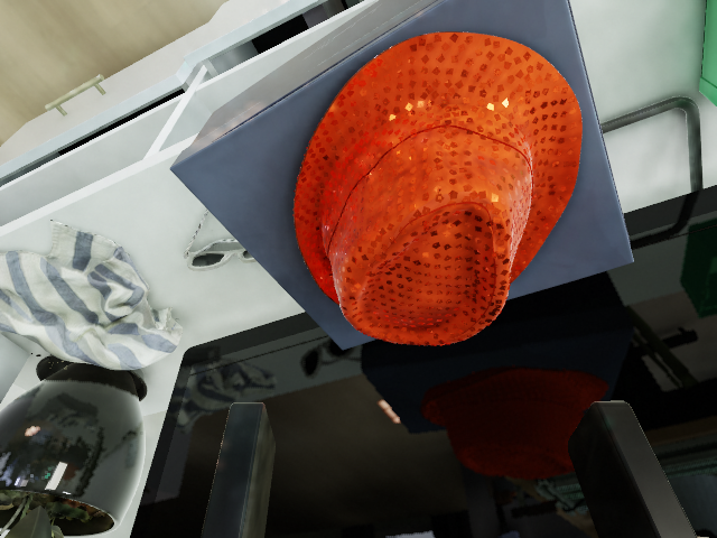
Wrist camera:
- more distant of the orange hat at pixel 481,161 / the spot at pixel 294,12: the spot at pixel 294,12
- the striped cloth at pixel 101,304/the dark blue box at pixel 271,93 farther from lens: the striped cloth
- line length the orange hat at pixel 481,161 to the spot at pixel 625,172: 13.0 inches
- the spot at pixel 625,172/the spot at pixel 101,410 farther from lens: the spot at pixel 101,410
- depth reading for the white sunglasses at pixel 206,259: 22.3 inches
